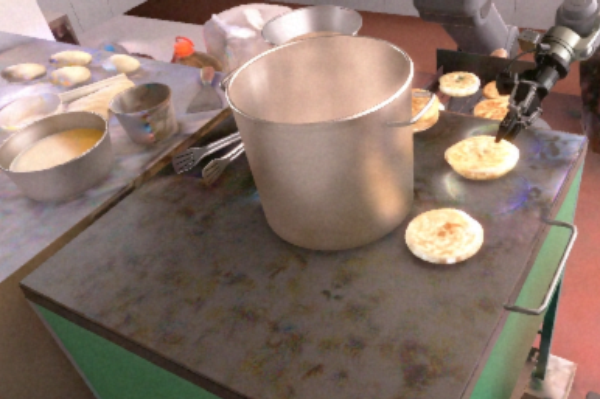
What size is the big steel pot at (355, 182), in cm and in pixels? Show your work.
Actual size ~ 37.0 cm
Edge pixels: (308, 37), (379, 237)
Size in pixels = sqrt((379 - 308)**2 + (237 - 37)**2) = 212 px
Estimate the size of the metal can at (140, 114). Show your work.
Actual size ~ 12.4 cm
Edge pixels: (116, 119), (173, 109)
Size in pixels = sqrt((173 - 116)**2 + (119 - 109)**2) = 58 px
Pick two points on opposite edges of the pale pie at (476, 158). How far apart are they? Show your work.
Actual size ~ 12.7 cm
Edge pixels: (446, 158), (517, 158)
Size in pixels = 517 - 446 = 71 px
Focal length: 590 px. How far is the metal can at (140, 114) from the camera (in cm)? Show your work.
Distance from the camera = focal length * actual size / size in pixels = 590 * 12.4 / 58 = 126.1 cm
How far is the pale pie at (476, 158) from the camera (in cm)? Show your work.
Distance from the camera = focal length * actual size / size in pixels = 590 * 12.7 / 71 = 105.5 cm
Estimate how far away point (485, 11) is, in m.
1.780
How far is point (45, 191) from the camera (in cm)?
119.4
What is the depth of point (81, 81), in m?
1.624
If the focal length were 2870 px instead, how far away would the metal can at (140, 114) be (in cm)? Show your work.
Distance from the camera = focal length * actual size / size in pixels = 2870 * 12.4 / 58 = 613.6 cm
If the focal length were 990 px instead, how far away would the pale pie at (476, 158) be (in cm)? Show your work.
Distance from the camera = focal length * actual size / size in pixels = 990 * 12.7 / 71 = 177.1 cm
